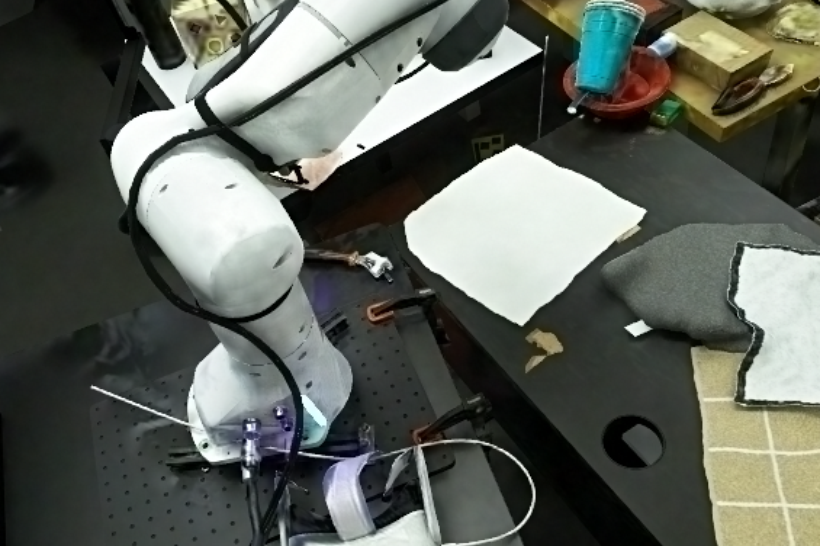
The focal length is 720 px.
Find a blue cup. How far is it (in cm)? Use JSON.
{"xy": [598, 44], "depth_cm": 113.7}
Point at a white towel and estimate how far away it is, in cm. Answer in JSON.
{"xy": [463, 235], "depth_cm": 114.3}
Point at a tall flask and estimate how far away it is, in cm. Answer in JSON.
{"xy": [150, 18], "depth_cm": 161.7}
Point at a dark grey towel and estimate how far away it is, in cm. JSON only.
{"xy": [679, 299], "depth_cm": 98.0}
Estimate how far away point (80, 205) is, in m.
2.552
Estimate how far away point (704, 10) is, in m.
1.280
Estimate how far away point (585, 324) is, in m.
1.015
